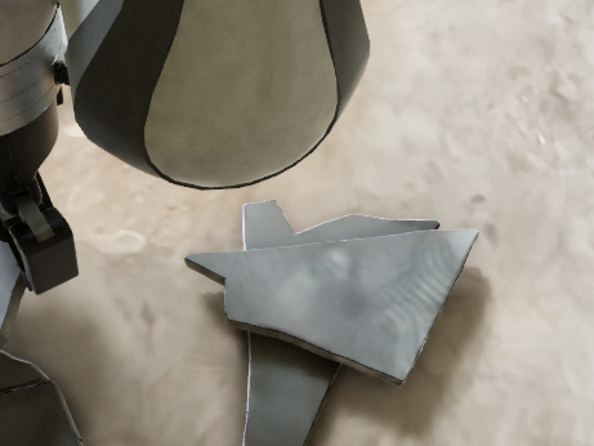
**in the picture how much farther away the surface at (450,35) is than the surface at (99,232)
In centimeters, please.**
9.0

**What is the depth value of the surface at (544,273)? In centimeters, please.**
55.7

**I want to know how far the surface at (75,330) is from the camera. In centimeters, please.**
51.9

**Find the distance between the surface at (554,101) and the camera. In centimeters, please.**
61.8

